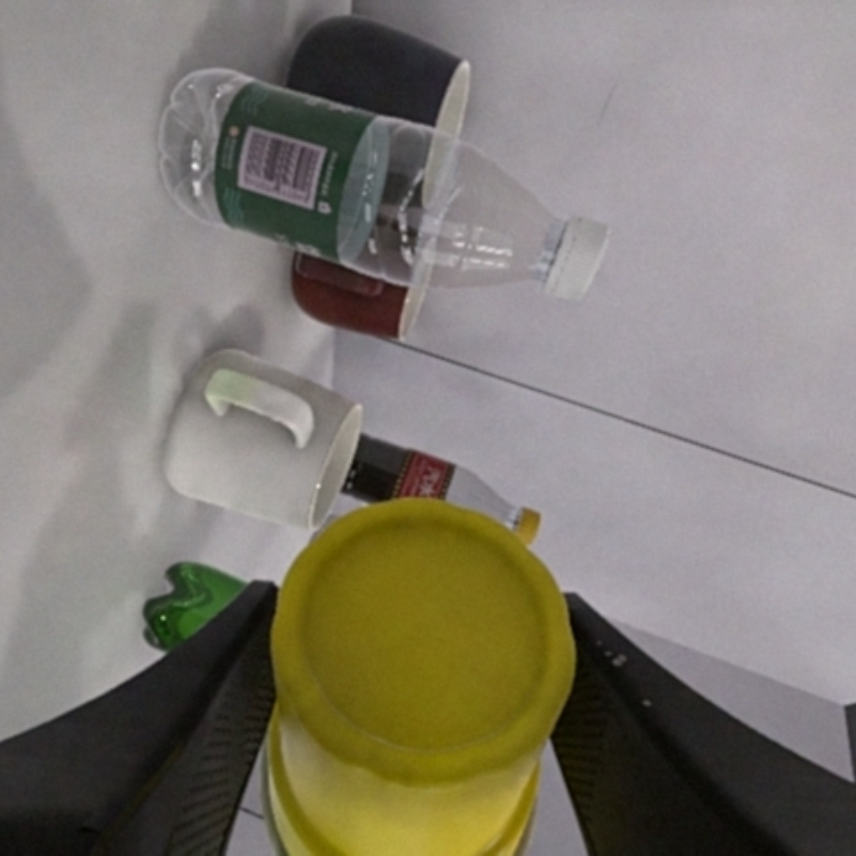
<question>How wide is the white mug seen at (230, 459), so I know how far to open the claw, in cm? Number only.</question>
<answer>8.5</answer>
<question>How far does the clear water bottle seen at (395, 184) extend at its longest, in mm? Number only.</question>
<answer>159</answer>
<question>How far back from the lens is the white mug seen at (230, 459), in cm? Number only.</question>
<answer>30.5</answer>
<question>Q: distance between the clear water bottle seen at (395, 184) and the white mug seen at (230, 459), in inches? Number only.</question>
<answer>6.6</answer>
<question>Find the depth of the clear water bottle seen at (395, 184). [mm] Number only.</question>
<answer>206</answer>
